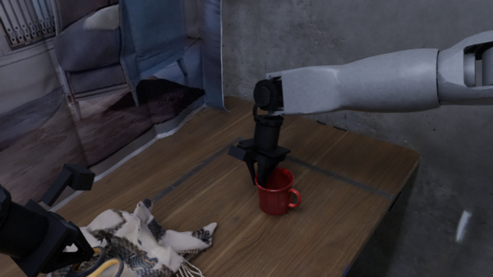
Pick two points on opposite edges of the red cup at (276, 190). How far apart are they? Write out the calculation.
Physical size ≈ 8.3 cm
Endpoints: (258, 197), (292, 186)
Size in the image = sqrt((292 - 258)^2 + (197 - 186)^2) = 36 px
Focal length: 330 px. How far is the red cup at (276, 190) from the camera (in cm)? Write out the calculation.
Depth = focal length * physical size / size in the image = 330 * 8.3 / 36 = 76.1 cm
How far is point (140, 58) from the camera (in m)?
0.97
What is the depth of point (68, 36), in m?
0.74
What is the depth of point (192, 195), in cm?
85.7
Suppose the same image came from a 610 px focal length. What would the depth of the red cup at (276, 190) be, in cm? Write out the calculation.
Depth = focal length * physical size / size in the image = 610 * 8.3 / 36 = 140.6 cm
